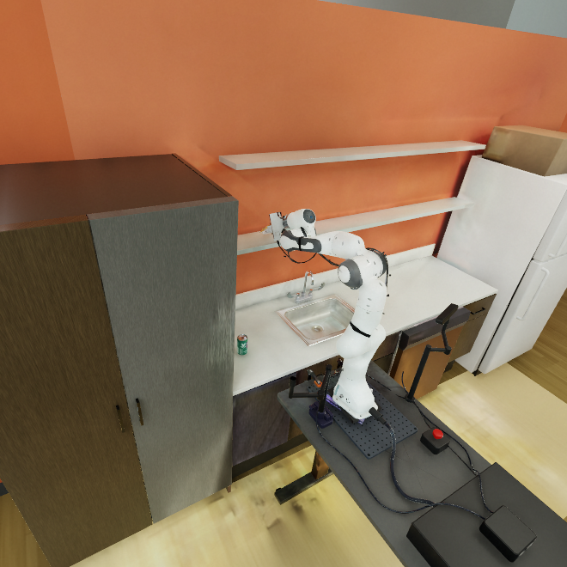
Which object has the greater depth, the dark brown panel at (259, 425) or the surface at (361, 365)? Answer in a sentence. My answer is the dark brown panel at (259, 425).
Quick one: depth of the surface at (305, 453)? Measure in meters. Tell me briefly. Approximately 2.50 m.
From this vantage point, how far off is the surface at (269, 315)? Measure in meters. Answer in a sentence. The camera is 2.34 m from the surface at (269, 315).
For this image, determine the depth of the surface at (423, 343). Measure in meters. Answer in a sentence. Its depth is about 2.48 m.
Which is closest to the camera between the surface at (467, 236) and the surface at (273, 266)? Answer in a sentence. The surface at (273, 266) is in front.
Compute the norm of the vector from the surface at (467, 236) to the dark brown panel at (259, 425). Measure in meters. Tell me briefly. Straight line: 2.19 m.
